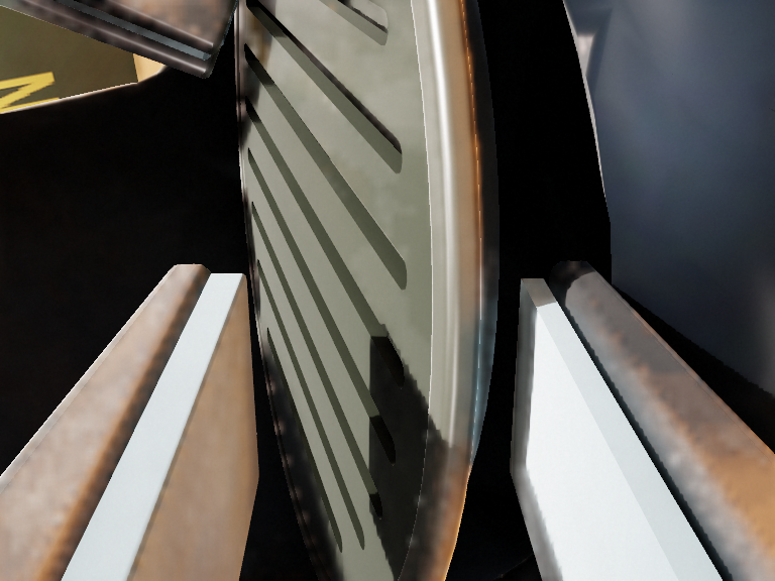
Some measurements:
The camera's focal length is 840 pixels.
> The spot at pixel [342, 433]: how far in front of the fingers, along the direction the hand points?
Roughly 2.2 centimeters ahead of the tips.
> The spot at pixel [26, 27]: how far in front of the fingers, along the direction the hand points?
Roughly 30.3 centimeters ahead of the tips.
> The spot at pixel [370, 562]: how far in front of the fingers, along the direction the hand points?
Roughly 1.0 centimeters ahead of the tips.
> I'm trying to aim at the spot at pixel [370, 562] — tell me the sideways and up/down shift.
0.1 centimeters left and 2.9 centimeters down in the gripper's own frame.
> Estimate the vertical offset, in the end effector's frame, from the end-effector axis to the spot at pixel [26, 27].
Offset is 1.3 centimeters up.
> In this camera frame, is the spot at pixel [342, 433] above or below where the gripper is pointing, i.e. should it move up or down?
It has to go down to point at the spot at pixel [342, 433].
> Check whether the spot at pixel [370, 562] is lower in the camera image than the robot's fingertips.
Yes.
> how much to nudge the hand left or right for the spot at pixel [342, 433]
For the spot at pixel [342, 433]: 0.5 centimeters left.
